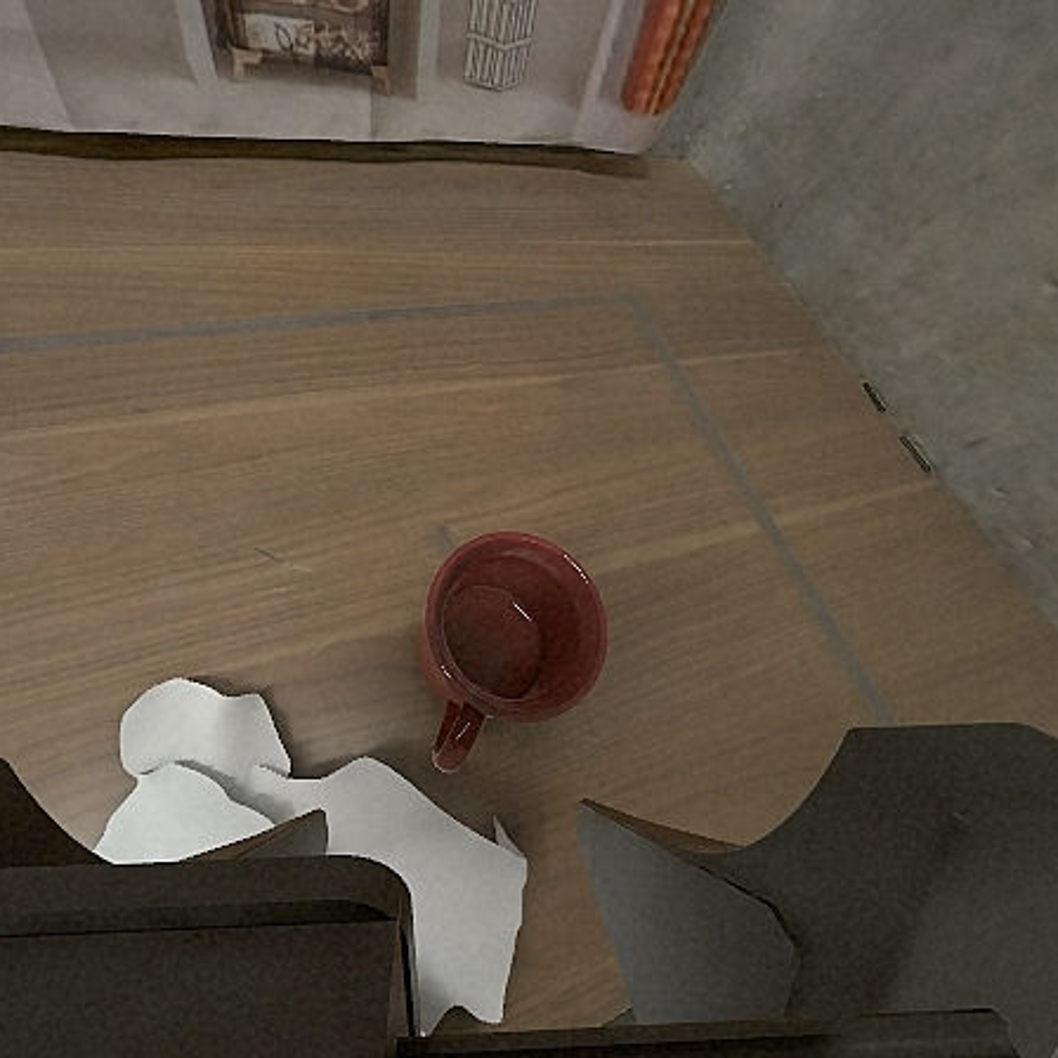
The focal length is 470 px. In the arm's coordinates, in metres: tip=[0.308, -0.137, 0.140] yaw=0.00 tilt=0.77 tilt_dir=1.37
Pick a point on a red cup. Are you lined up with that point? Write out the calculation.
Red cup: at (480, 638)
Spot straight below the gripper: (408, 780)
Offset right in the picture ≈ 0.043 m
Offset up in the picture ≈ 0.076 m
Picture right, in the arm's axes = (cos(yaw), sin(yaw)) = (cos(0.00), sin(0.00)) = (1.000, 0.000)
Picture up, in the arm's axes = (-sin(yaw), cos(yaw)) = (0.000, 1.000)
Move = offset right × picture right + offset up × picture up = 0.043 × (1.000, 0.000) + 0.076 × (0.000, 1.000) = (0.043, 0.076) m
New position = tip + move = (0.308, -0.137) + (0.043, 0.076) = (0.351, -0.061) m
Length of the move = √(0.043² + 0.076²) = 0.087 m
Lined up (within 0.02 m)? 0.087 ≥ 0.02, so no
